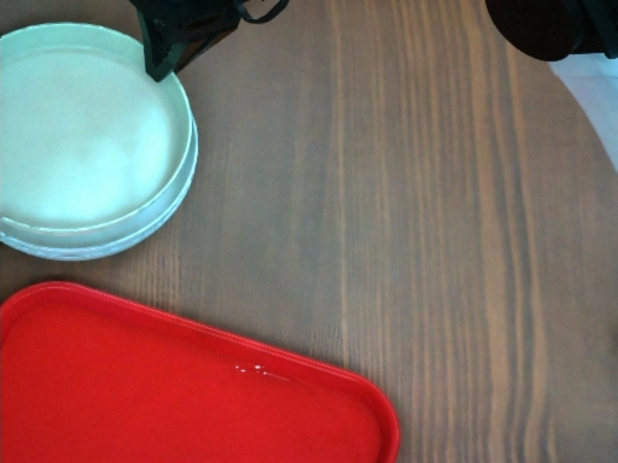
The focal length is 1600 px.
Along the camera's viewing axis, point column 558, row 270 is 1209 millimetres out.
Seen from the camera, point column 391, row 7 lies at a depth of 1319 millimetres.
From the viewpoint of this photo, point column 354, row 113 is 1264 millimetres away.
Point column 128, row 294 is at a depth of 1170 millimetres.
Point column 128, row 294 and point column 41, row 335 are 71 millimetres apart.
The camera sees point column 41, row 335 at a depth of 1141 millimetres.
Point column 558, row 270 and point column 391, row 7 are 269 millimetres apart.
